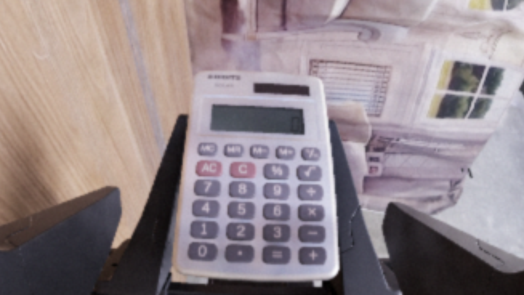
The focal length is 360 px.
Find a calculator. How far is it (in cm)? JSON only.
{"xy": [244, 218], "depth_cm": 12.2}
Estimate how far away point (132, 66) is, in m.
0.421
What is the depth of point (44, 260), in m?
0.070
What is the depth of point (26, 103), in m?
0.224
